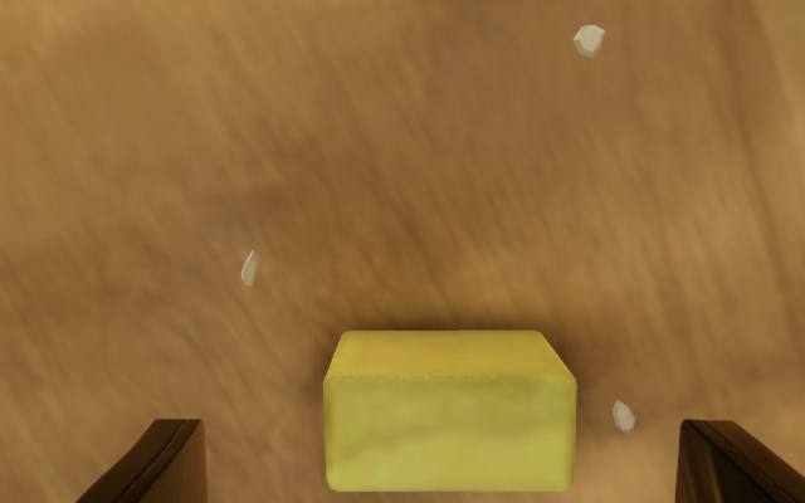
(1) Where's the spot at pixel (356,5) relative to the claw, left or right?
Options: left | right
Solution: left
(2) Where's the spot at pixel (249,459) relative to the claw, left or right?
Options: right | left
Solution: left
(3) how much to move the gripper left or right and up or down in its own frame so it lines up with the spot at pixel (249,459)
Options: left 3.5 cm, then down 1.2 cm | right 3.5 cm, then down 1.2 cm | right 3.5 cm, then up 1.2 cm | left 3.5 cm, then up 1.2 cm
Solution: left 3.5 cm, then down 1.2 cm
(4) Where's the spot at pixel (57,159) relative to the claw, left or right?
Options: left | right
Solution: left
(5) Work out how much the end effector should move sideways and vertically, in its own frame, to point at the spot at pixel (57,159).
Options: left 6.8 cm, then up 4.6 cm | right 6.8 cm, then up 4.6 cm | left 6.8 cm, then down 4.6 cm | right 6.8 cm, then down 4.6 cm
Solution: left 6.8 cm, then up 4.6 cm
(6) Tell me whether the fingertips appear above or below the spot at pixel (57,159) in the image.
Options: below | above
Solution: below
